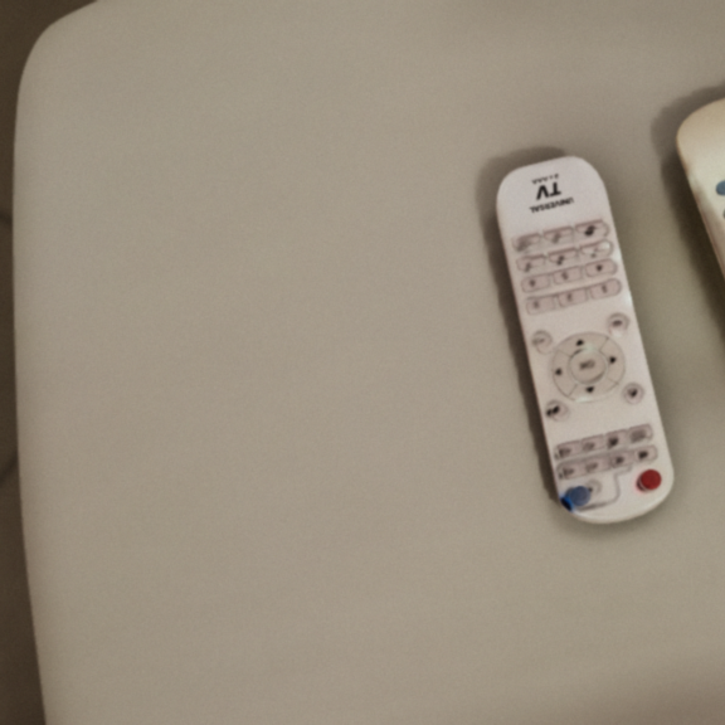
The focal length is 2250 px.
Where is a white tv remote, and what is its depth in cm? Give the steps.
Pixel: (550, 281)
Opposite edges: (527, 354), (638, 328)
Apparent size = √((638 − 527)² + (354 − 328)²) = 114 px
Real size ≈ 4.4 cm
Depth = focal length × real size / apparent size = 2250 × 4.4 / 114 = 86.8 cm
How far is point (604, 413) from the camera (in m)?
0.861
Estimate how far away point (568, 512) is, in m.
0.852
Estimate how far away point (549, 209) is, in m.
0.895
